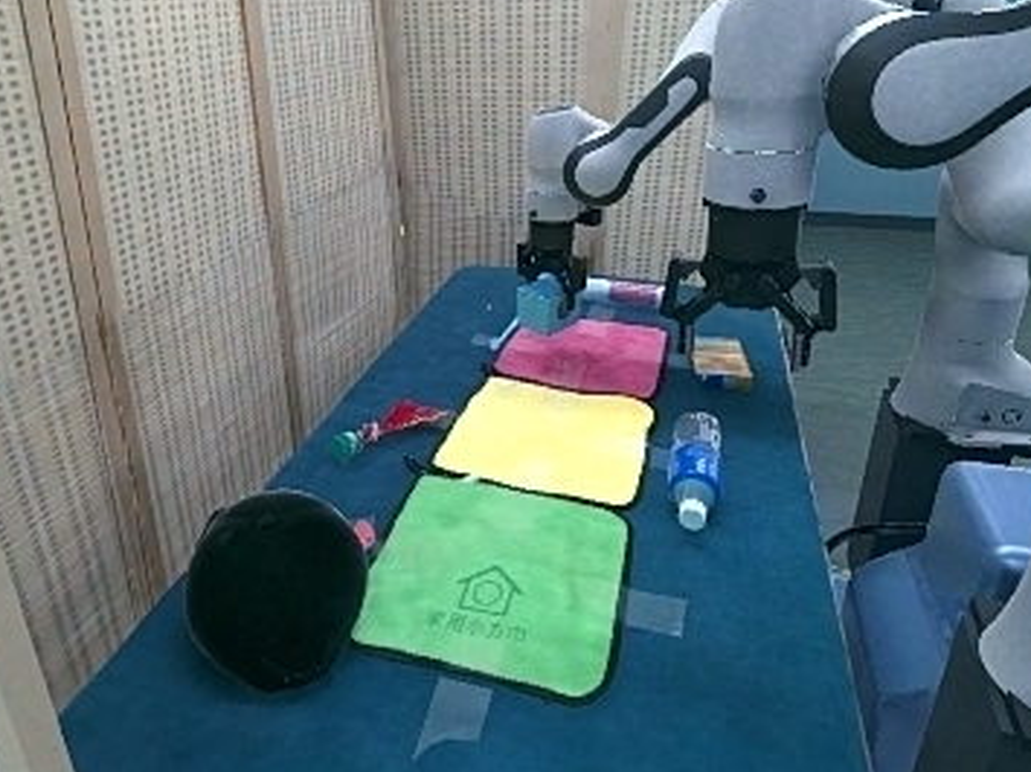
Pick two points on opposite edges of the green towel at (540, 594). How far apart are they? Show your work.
Physical size ≈ 35.3 cm
Edge pixels: (375, 551), (682, 632)
Size in pixels = sqrt((682 - 375)^2 + (632 - 551)^2) = 318 px
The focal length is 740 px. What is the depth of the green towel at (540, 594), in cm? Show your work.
Depth = focal length * physical size / size in pixels = 740 * 35.3 / 318 = 82.1 cm
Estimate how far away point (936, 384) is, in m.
1.059
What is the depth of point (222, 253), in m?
1.320
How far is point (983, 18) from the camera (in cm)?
45.1
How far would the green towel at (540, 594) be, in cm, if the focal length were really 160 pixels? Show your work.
Depth = focal length * physical size / size in pixels = 160 * 35.3 / 318 = 17.8 cm
